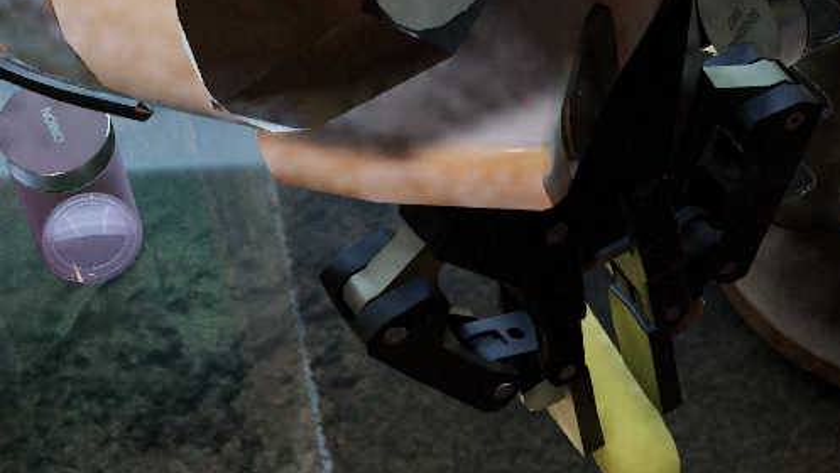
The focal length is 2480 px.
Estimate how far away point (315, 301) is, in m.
1.016
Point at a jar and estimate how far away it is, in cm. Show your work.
Location: (80, 247)
Endpoints: (32, 233), (134, 201)
Apparent span = sqrt((134 - 32)^2 + (233 - 201)^2) = 107 px
Physical span ≈ 4.3 cm
Depth = focal length * physical span / apparent span = 2480 * 4.3 / 107 = 99.7 cm
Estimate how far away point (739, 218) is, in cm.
64.5
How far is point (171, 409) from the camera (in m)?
0.995
